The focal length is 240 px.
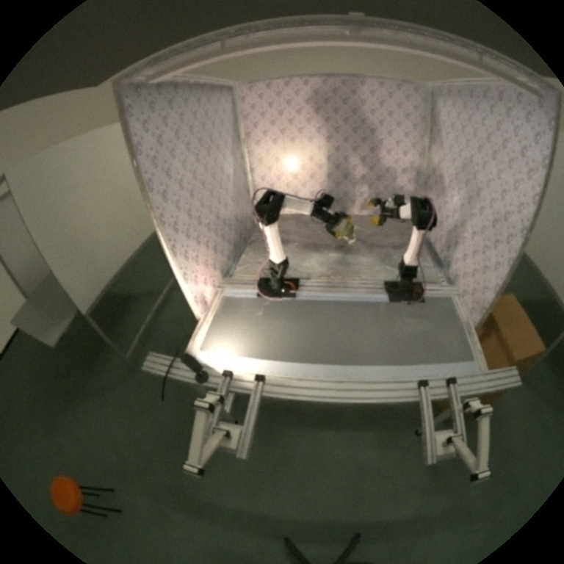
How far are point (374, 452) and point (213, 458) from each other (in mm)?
994

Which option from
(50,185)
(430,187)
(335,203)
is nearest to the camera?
(50,185)

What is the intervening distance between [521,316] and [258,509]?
177.7 cm

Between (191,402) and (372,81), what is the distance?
8.003 feet

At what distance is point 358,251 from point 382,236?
25.4cm

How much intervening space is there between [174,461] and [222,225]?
1.52 m

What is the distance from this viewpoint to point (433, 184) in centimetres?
120.0

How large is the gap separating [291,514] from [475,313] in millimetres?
1408

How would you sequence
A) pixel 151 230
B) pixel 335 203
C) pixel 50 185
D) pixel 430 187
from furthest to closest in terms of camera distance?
1. pixel 151 230
2. pixel 335 203
3. pixel 430 187
4. pixel 50 185

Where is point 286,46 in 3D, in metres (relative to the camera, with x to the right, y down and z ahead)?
(0.010, -0.515, 0.334)

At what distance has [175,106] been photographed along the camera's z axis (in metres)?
0.66

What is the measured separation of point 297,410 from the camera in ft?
4.51

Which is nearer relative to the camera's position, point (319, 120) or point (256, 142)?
point (319, 120)

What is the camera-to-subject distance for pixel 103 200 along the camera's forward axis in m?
1.28

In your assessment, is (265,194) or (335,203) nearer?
(265,194)

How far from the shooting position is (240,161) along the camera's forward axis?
137.7cm

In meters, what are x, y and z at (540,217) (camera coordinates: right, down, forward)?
(1.956, -0.486, 0.956)

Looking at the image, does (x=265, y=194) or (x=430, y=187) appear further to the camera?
(x=430, y=187)

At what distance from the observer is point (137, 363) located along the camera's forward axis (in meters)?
1.72

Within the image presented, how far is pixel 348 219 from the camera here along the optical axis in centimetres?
111.4

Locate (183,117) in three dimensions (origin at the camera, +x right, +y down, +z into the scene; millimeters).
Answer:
(-392, -654, 722)

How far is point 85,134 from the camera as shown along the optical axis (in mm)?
969

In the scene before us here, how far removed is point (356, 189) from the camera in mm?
1507
